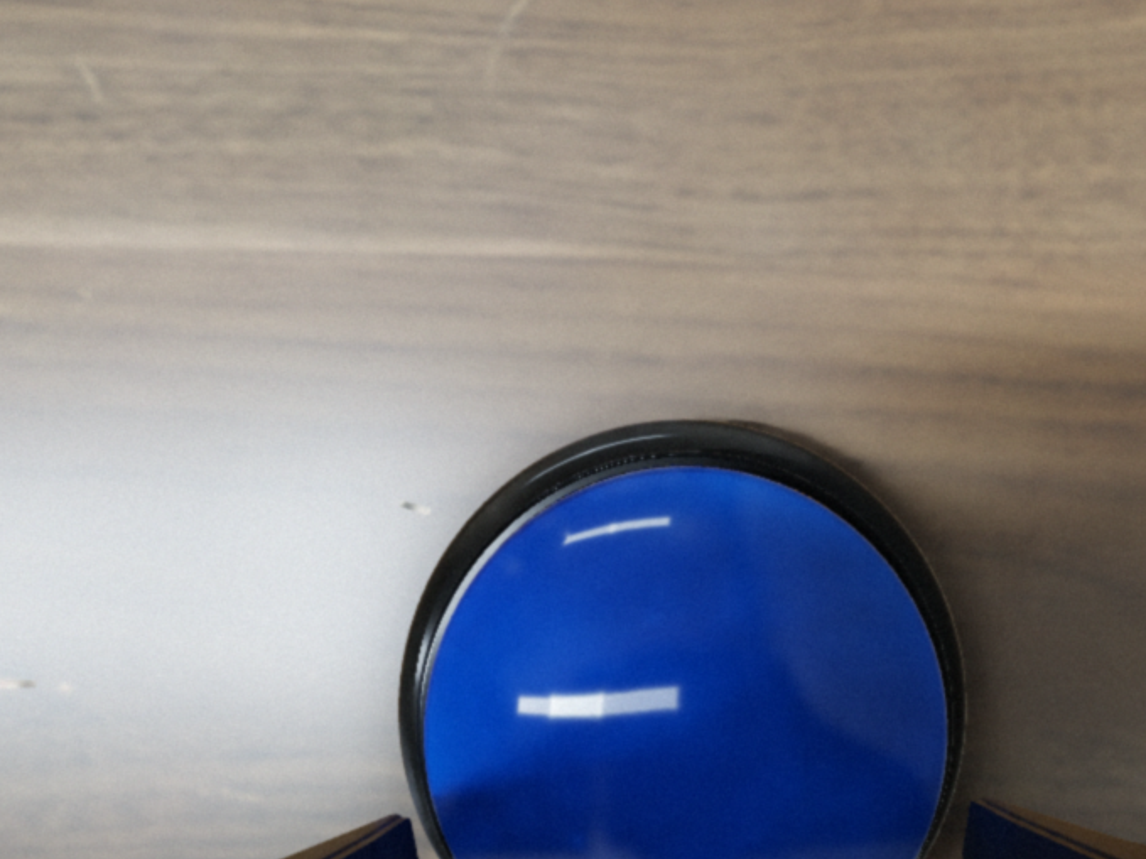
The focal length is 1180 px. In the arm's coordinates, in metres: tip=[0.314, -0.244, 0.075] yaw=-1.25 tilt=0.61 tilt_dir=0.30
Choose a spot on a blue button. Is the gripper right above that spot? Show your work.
Blue button: pixel (675, 653)
Going straight down, the gripper lands at: (689, 803)
Gap right in the image ≈ -0.001 m
Gap up in the image ≈ 0.025 m
Image right, in the arm's axes = (cos(yaw), sin(yaw)) = (cos(-1.25), sin(-1.25)) = (0.315, -0.949)
Image up, in the arm's axes = (-sin(yaw), cos(yaw)) = (0.949, 0.315)
Move = gap right · image right + gap up · image up = -0.001 · (0.315, -0.949) + 0.025 · (0.949, 0.315) = (0.023, 0.009) m
Goal = tip + move = (0.314, -0.244) + (0.023, 0.009) = (0.337, -0.235) m
Distance to move = √(0.023² + 0.009²) = 0.025 m
Lined up (within 0.02 m)? 0.025 ≥ 0.02, so no
